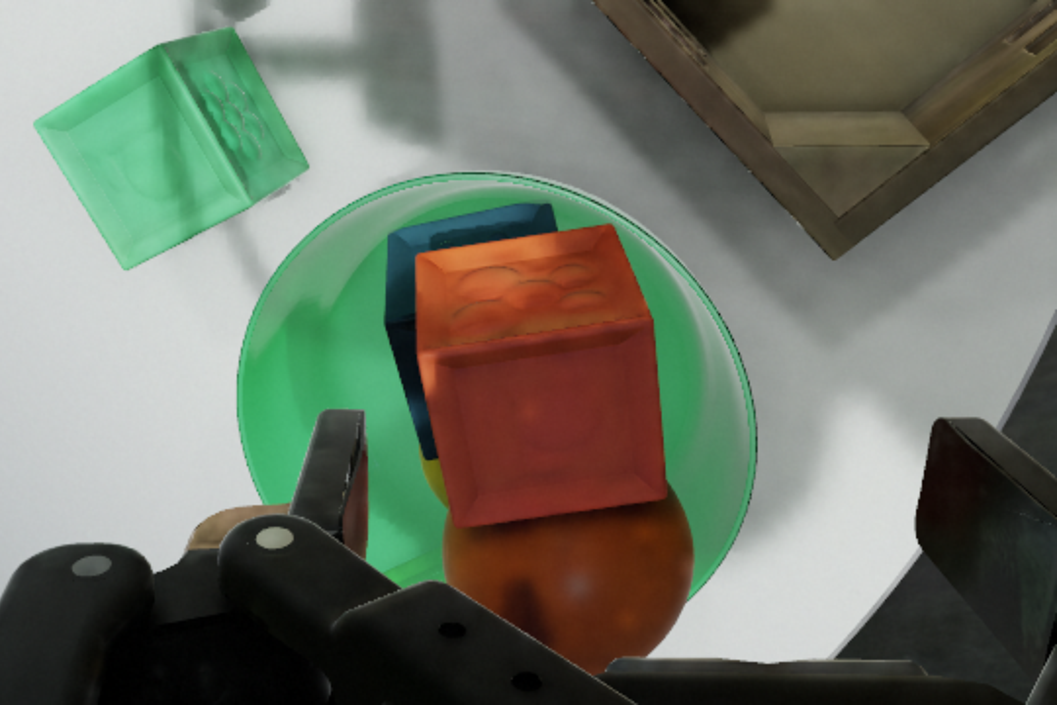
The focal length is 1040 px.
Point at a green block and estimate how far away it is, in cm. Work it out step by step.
Pixel: (171, 163)
Edges: (80, 200), (266, 88)
Size in the image = √((266 − 80)² + (200 − 88)²) = 217 px
Physical size ≈ 7.4 cm
Depth = focal length × physical size ÷ size in the image = 1040 × 7.4 ÷ 217 = 35.5 cm
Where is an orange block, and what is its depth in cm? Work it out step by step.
Pixel: (568, 312)
Edges: (520, 237), (560, 514)
Size in the image = √((560 − 520)² + (514 − 237)²) = 280 px
Physical size ≈ 7.4 cm
Depth = focal length × physical size ÷ size in the image = 1040 × 7.4 ÷ 280 = 27.5 cm
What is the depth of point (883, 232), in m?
0.331
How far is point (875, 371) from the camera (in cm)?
34.9
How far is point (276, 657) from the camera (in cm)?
11.4
